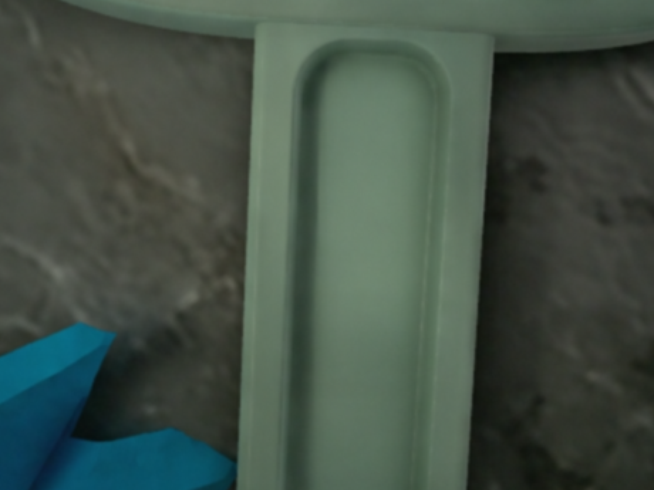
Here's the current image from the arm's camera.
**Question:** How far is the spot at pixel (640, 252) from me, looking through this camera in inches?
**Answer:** roughly 3.3 in

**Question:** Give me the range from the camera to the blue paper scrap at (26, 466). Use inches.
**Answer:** roughly 3.2 in

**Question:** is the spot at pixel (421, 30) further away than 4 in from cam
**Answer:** no

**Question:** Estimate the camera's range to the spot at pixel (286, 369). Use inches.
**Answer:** roughly 2.9 in

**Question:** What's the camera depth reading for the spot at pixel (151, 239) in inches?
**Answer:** roughly 3.3 in

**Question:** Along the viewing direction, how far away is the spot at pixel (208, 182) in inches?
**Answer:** roughly 3.3 in

